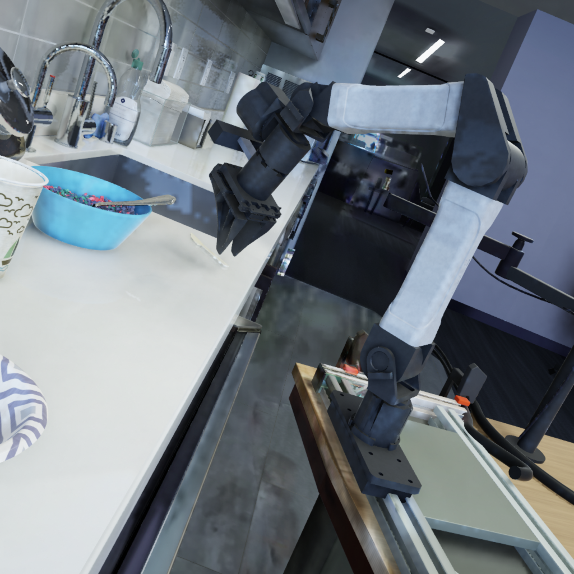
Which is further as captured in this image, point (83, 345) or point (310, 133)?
point (310, 133)

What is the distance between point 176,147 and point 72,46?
0.924m

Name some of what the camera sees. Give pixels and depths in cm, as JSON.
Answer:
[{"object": "blue bowl", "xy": [78, 231], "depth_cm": 79.4}]

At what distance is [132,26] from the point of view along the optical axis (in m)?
1.696

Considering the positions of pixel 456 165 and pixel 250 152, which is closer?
pixel 456 165

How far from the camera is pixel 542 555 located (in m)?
0.739

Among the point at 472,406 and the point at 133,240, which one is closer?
the point at 133,240

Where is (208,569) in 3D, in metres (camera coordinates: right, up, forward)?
(-0.202, -0.725, 1.563)

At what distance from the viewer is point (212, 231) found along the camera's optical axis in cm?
170.1

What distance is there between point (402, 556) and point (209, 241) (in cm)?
63.5

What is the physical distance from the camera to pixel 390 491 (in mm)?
721

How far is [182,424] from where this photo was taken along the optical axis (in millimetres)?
636

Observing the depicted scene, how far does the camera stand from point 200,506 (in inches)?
69.98

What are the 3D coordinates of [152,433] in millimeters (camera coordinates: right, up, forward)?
(-108, -117, 487)

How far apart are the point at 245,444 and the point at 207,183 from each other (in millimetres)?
988

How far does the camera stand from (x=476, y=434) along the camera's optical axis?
0.974m

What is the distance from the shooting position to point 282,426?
7.880ft

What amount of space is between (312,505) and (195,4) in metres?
1.774
